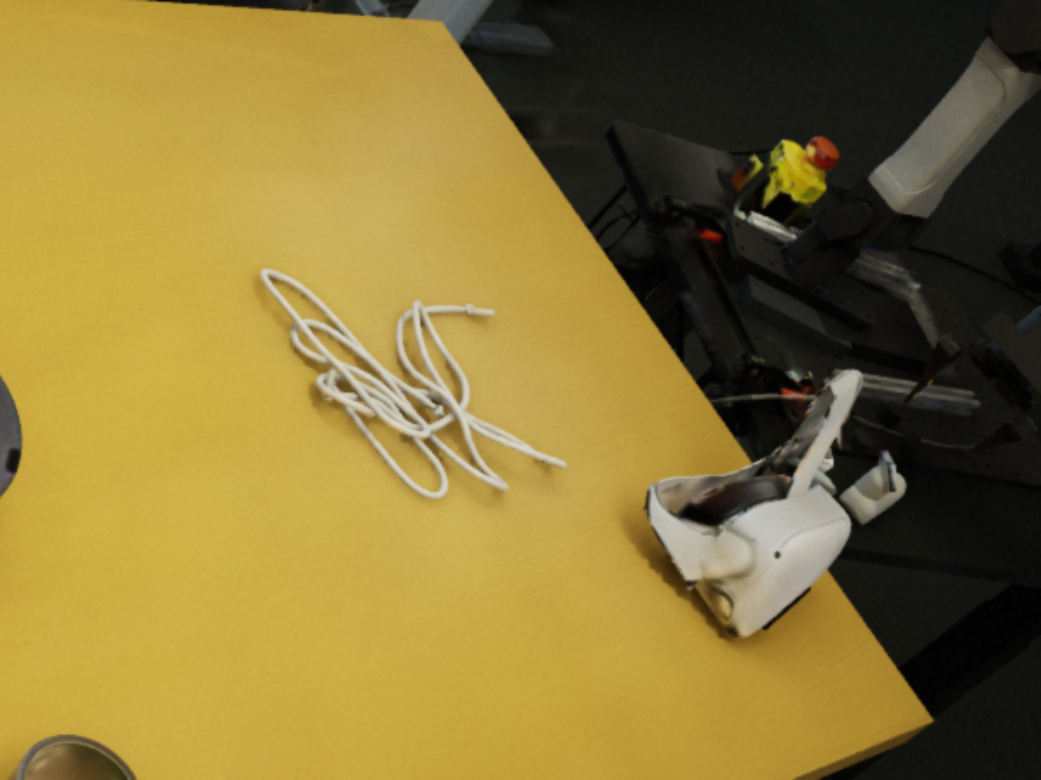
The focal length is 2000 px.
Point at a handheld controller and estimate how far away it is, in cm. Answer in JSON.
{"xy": [867, 494], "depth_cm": 200.3}
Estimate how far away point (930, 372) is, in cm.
199.8
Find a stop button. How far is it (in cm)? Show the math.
Position in the image: (782, 170)
Opposite edges: (734, 188), (824, 179)
Size in pixels = sqrt((824 - 734)^2 + (188 - 179)^2) = 90 px
Physical size: about 10.5 cm
Depth = focal length * physical size / size in pixels = 2000 * 10.5 / 90 = 233.3 cm
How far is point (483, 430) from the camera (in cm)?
173.8
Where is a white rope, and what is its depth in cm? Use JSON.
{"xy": [354, 344], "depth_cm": 173.6}
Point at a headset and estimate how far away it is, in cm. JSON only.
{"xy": [757, 554], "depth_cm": 172.3}
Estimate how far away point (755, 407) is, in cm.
205.9
